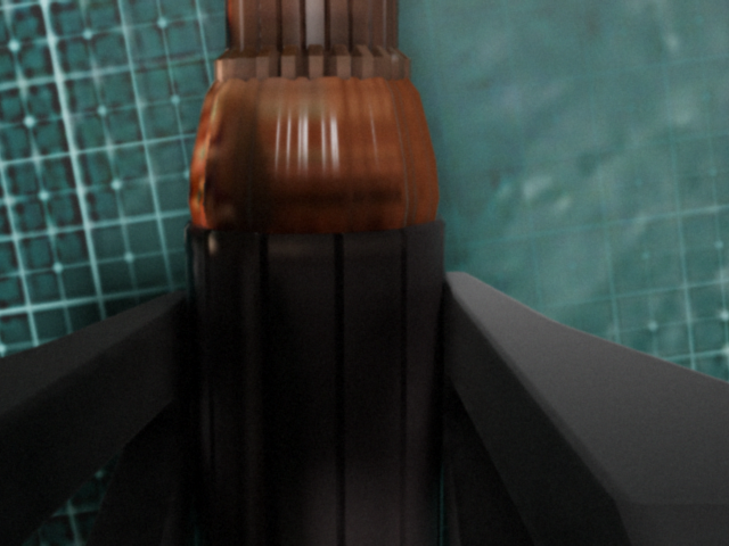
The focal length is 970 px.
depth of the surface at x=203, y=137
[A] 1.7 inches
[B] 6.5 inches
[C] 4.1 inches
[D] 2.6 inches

C

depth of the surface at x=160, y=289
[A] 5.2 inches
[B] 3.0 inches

A

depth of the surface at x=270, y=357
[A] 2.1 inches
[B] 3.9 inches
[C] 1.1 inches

B

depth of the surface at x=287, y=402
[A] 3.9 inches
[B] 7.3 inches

A

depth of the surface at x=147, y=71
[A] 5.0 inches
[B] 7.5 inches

A

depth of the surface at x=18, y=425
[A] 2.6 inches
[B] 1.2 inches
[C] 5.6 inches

A

